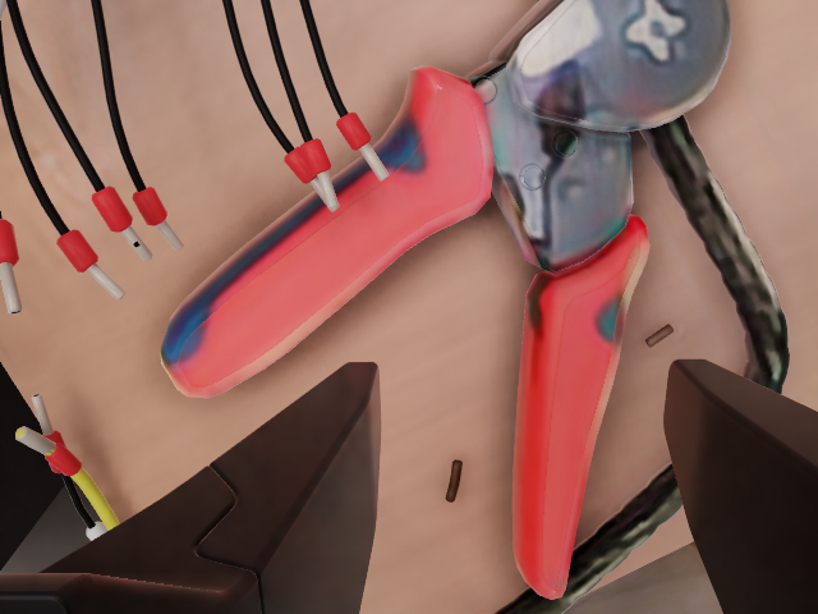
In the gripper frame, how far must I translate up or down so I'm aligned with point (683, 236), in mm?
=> 23 millimetres down
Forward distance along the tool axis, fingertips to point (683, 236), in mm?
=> 138 millimetres
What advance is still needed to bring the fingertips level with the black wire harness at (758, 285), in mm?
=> 125 millimetres
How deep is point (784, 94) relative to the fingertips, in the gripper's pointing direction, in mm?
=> 149 millimetres
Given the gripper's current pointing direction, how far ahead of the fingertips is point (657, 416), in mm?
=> 127 millimetres
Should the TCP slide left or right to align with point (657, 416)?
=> Right
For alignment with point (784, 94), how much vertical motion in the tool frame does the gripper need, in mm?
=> 16 millimetres up
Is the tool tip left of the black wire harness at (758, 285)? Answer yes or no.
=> Yes
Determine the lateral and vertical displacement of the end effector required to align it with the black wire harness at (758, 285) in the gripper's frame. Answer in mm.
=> 80 millimetres right, 34 millimetres down
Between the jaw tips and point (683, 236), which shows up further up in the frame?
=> Point (683, 236)
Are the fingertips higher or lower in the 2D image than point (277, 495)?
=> Higher
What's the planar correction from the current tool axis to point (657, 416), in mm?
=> 58 millimetres right, 78 millimetres down
